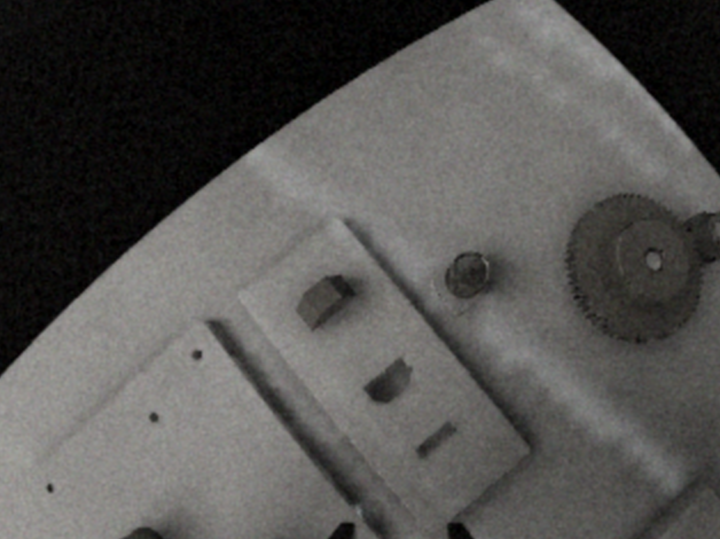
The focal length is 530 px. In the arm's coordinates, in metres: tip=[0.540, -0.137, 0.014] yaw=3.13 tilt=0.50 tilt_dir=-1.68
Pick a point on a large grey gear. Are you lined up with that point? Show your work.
Large grey gear: pixel (597, 255)
Going straight down, the gripper lands at: (396, 502)
Offset right in the image ≈ 0.080 m
Offset up in the image ≈ 0.095 m
Image right, in the arm's axes = (cos(yaw), sin(yaw)) = (cos(3.13), sin(3.13)) = (-1.000, 0.012)
Image up, in the arm's axes = (-sin(yaw), cos(yaw)) = (-0.012, -1.000)
Move = offset right × image right + offset up × image up = 0.080 × (-1.000, 0.012) + 0.095 × (-0.012, -1.000) = (-0.081, -0.094) m
New position = tip + move = (0.540, -0.137) + (-0.081, -0.094) = (0.459, -0.231) m
Length of the move = √((-0.081)² + (-0.094)²) = 0.124 m
Lined up (within 0.02 m)? 0.124 ≥ 0.02, so no
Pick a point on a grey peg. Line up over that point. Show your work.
Grey peg: pixel (326, 290)
Going straight down, the gripper lands at: (396, 502)
Offset right in the image ≈ -0.025 m
Offset up in the image ≈ 0.077 m
Image right, in the arm's axes = (cos(yaw), sin(yaw)) = (cos(3.13), sin(3.13)) = (-1.000, 0.012)
Image up, in the arm's axes = (-sin(yaw), cos(yaw)) = (-0.012, -1.000)
Move = offset right × image right + offset up × image up = -0.025 × (-1.000, 0.012) + 0.077 × (-0.012, -1.000) = (0.024, -0.077) m
New position = tip + move = (0.540, -0.137) + (0.024, -0.077) = (0.564, -0.214) m
Length of the move = √(0.024² + (-0.077)²) = 0.081 m
Lined up before the move (within 0.02 m)? 0.081 ≥ 0.02, so no
